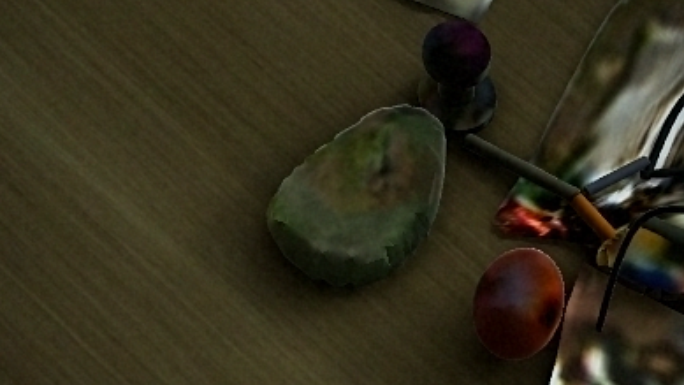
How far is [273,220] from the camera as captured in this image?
1.515 m

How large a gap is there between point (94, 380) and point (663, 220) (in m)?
0.322

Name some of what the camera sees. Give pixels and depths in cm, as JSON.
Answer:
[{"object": "short dark rod", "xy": [625, 174], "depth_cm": 153.8}, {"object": "orange pen", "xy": [600, 224], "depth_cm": 152.0}]

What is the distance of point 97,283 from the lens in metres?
1.529

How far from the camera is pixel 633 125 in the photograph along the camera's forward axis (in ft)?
5.111

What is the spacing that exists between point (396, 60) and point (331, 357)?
18.7cm

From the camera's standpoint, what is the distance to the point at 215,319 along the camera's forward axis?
151.8cm

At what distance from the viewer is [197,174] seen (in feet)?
5.108

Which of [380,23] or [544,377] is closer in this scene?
[544,377]

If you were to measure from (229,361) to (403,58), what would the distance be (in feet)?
0.685

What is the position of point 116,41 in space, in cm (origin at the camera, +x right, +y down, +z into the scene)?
(-12.9, -8.7, 159.6)

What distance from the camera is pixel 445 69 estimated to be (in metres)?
1.514

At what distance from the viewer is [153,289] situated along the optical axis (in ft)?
5.009

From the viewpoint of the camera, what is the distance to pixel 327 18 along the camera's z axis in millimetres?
1599

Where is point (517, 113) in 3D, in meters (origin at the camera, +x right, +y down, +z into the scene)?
(0.099, -0.045, 1.568)

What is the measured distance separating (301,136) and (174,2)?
0.377 feet
